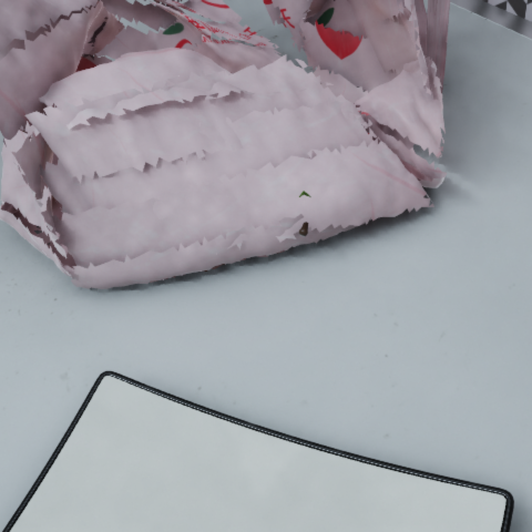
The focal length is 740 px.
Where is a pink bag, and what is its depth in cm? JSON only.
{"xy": [133, 142], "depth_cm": 43.1}
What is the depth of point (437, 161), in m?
0.545
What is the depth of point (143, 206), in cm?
44.3
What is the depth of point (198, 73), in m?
0.461
